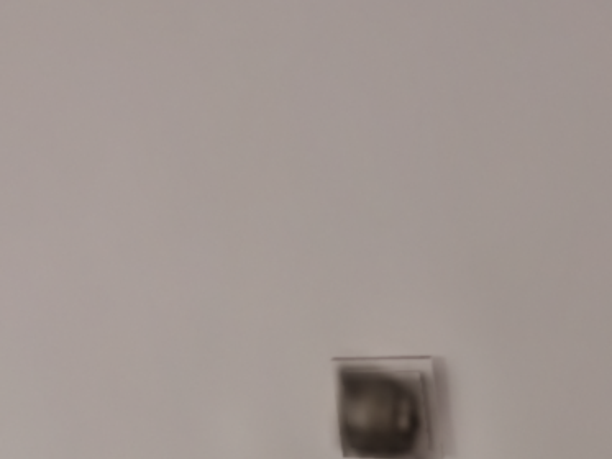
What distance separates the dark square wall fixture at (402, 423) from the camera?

607 millimetres.

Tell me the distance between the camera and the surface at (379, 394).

611 millimetres.

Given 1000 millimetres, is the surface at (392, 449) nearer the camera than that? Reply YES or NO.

YES.

